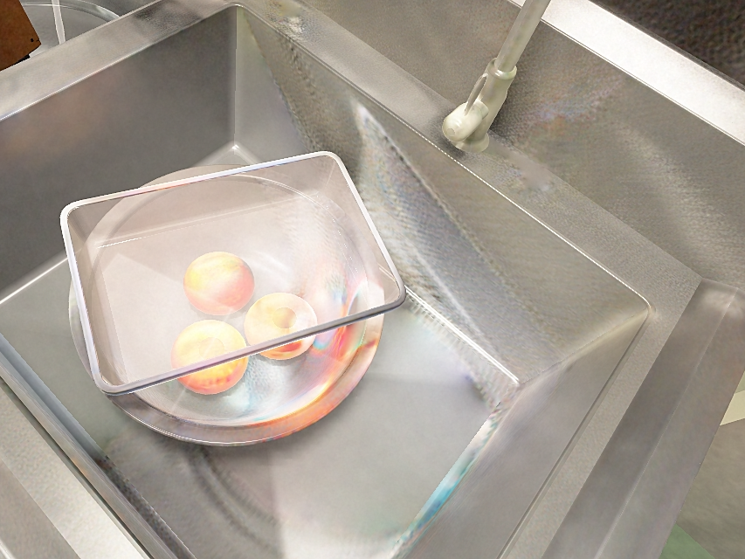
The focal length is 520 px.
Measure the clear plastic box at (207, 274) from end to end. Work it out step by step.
Real size ≈ 28.9 cm
Edges: (76, 302), (381, 238)
Apparent size = √((381 - 76)² + (302 - 238)²) = 312 px
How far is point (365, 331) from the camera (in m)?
0.529
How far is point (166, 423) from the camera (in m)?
0.459
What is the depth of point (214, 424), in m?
0.473
